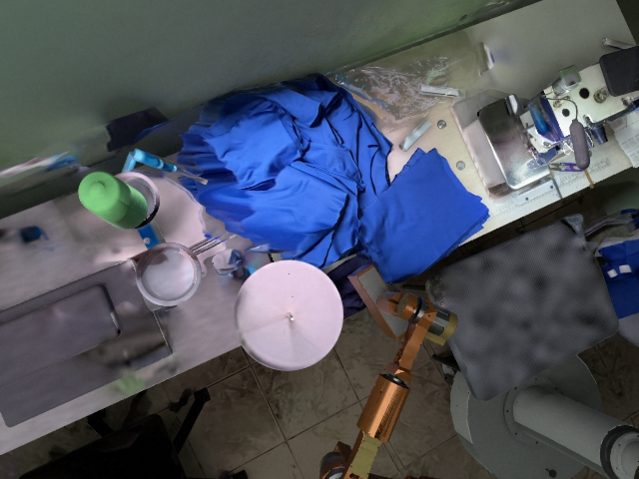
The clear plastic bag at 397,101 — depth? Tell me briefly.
4.0 ft or so.

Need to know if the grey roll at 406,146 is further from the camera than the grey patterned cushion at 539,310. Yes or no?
no

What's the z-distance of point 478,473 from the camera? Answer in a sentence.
Point 478,473 sits about 6.5 ft away.

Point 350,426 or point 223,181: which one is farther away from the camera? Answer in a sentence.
Point 350,426 is farther.

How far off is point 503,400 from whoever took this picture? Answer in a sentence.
The depth is 5.5 ft.

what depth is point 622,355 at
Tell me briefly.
Roughly 6.9 ft.

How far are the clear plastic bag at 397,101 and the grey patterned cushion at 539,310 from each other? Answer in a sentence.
I get 2.6 ft.

